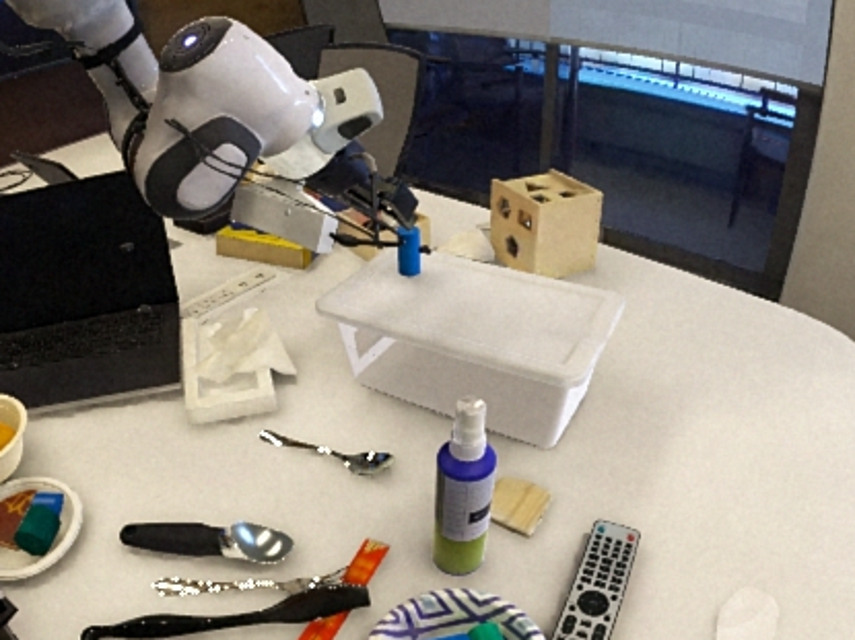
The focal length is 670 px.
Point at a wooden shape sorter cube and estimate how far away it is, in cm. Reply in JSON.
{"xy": [557, 227], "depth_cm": 103.8}
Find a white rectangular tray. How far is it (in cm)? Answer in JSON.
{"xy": [248, 385], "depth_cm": 86.1}
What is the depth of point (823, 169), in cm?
164.0
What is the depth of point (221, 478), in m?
0.729
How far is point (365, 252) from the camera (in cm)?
116.8
